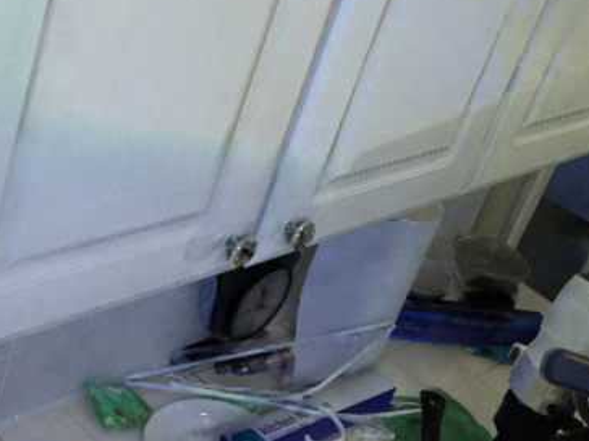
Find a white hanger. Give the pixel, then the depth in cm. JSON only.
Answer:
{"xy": [390, 323], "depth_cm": 188.2}

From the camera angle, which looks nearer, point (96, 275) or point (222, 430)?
point (96, 275)

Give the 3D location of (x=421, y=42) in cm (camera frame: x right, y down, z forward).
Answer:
(11.9, -16.7, 117.3)

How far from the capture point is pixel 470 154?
4.593 feet

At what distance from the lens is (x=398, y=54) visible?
115.3 cm

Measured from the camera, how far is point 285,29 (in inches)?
39.52

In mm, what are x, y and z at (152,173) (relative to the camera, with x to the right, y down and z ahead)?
(-111, -37, 976)

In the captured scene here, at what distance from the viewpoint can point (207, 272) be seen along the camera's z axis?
1125 mm

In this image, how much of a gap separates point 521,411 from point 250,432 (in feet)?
1.171

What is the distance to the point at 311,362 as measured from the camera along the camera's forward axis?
1.854 m

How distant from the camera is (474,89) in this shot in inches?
52.20

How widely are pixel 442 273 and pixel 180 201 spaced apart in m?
1.206

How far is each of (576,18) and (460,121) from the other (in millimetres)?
198

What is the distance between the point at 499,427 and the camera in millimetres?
1529

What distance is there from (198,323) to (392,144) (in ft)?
2.169

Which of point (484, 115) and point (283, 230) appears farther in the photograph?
point (484, 115)

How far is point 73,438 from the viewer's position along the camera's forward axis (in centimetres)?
160.9

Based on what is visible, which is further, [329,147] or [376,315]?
[376,315]
